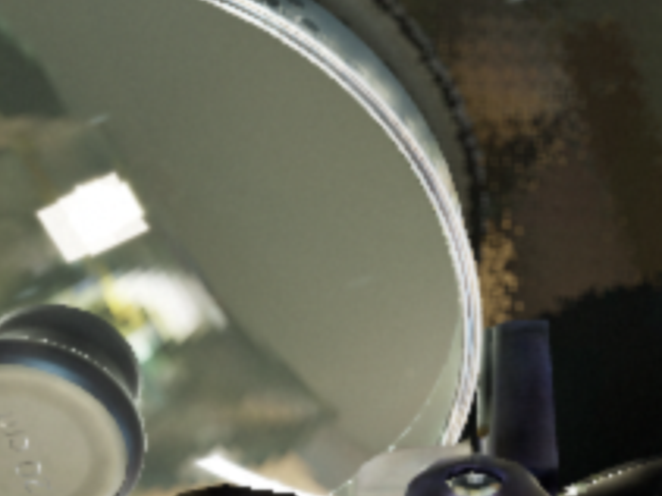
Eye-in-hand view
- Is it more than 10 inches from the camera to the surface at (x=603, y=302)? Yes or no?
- yes
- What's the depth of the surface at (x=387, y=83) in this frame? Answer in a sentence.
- In camera coordinates, the surface at (x=387, y=83) has a depth of 0.363 metres.
